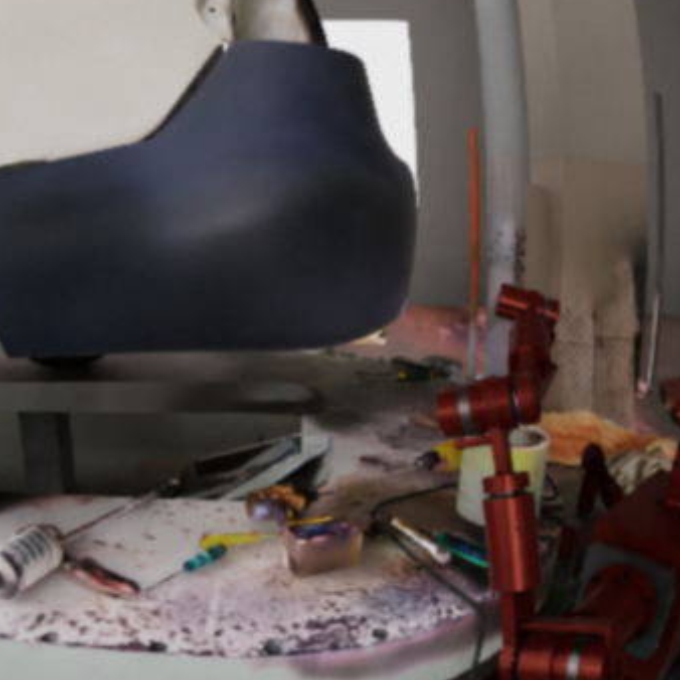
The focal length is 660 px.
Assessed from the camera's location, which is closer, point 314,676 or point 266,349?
point 314,676

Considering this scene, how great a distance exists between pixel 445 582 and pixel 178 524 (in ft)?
1.578

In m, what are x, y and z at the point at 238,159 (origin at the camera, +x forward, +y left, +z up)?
(0.846, 0.127, 0.241)

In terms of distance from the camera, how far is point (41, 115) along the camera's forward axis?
805mm

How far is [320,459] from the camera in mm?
1593

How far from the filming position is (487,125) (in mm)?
2564

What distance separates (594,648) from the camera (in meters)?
0.648

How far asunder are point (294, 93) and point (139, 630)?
759mm

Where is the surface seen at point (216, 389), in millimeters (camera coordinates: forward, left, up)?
(2165, 414, -165)

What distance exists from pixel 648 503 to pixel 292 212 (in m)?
0.703

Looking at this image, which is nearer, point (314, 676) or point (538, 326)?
point (314, 676)

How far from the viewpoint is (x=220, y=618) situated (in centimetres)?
81.8

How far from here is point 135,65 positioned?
826mm

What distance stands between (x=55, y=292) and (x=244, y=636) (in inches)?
20.83

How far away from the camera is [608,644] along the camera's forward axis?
0.641m

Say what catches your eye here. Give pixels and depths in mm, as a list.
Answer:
- slide hammer [23,564]: 804 mm
- dark bumper cover [260,252]: 870 mm

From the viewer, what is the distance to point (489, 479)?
76.7 centimetres
